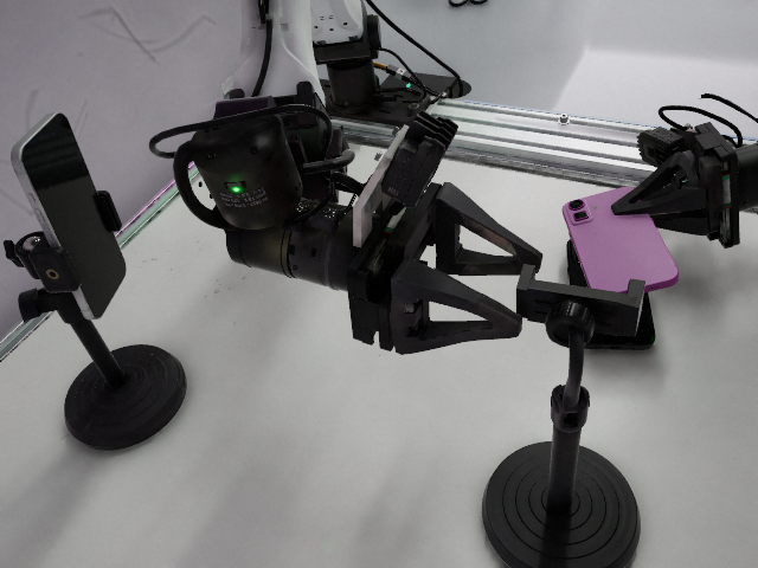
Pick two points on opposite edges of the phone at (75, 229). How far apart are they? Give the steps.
Actual size ≈ 14.8 cm
Edges: (33, 126), (107, 307)
Size in pixels = sqrt((107 - 33)^2 + (307 - 126)^2) = 196 px
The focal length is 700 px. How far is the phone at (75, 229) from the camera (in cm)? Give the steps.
Distance from the camera = focal length * actual size / size in pixels = 700 * 14.8 / 196 = 52.9 cm
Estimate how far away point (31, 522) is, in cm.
58.7
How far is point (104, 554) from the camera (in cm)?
55.7
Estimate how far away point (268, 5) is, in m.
0.52
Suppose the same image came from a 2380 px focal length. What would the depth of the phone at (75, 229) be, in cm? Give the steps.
Distance from the camera = focal length * actual size / size in pixels = 2380 * 14.8 / 196 = 179.7 cm
